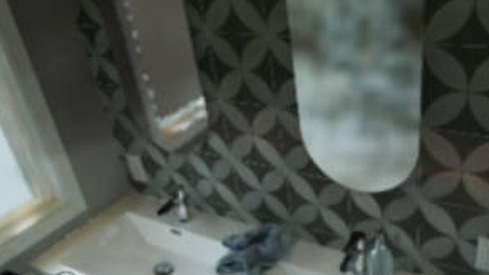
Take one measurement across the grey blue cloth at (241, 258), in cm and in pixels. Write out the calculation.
Real span ~ 23.5 cm
Endpoints: (216, 266), (284, 245)
Span in pixels = sqrt((284 - 216)**2 + (266 - 245)**2) = 71 px
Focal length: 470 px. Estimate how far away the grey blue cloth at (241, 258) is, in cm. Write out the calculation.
Distance from the camera = focal length * real span / span in pixels = 470 * 23.5 / 71 = 155.6 cm
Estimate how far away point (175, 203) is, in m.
1.760
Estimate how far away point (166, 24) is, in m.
1.481
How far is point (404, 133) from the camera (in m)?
1.244
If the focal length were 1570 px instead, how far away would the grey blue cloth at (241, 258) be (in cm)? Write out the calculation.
Distance from the camera = focal length * real span / span in pixels = 1570 * 23.5 / 71 = 519.6 cm
